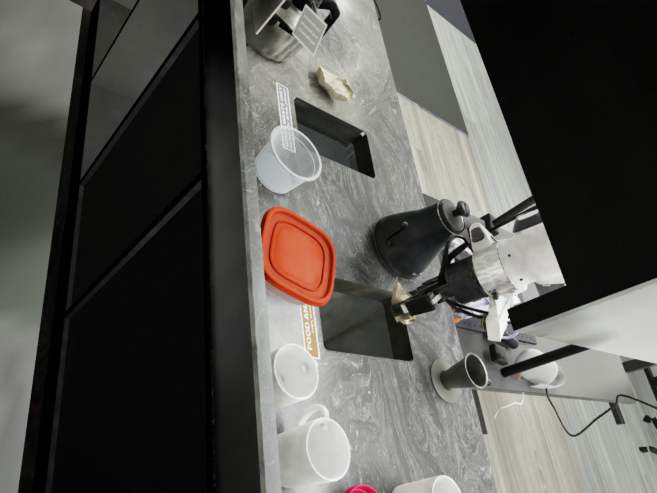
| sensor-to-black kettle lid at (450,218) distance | 104.9 centimetres. |
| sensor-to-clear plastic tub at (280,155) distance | 103.3 centimetres. |
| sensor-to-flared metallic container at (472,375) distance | 106.9 centimetres. |
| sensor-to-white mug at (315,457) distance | 75.4 centimetres. |
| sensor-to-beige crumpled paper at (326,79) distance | 123.2 centimetres. |
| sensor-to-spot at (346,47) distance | 145.0 centimetres. |
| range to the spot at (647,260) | 34.7 centimetres. |
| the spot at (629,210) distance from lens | 36.3 centimetres. |
